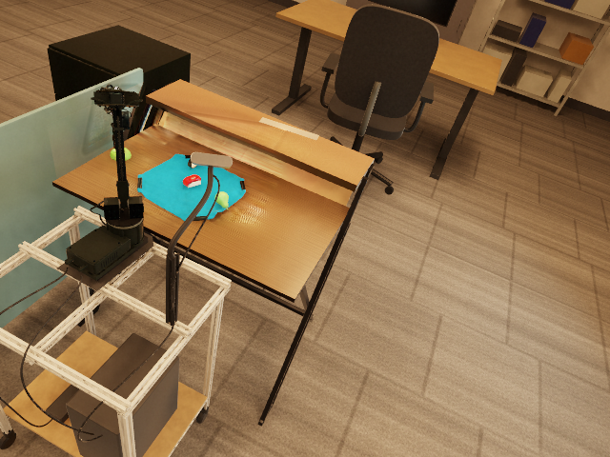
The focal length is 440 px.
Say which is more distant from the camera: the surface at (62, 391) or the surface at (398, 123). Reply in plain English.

The farther one is the surface at (398, 123).

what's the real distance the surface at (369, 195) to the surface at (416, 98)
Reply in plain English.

approx 0.7m

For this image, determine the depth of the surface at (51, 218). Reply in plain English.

The camera is 1.7m from the surface at (51, 218).

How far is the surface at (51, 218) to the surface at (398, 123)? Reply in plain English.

Straight line: 1.9m.

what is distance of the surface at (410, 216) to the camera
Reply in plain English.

It's roughly 2.8m from the lens.

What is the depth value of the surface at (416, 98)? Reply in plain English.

About 2.4m.

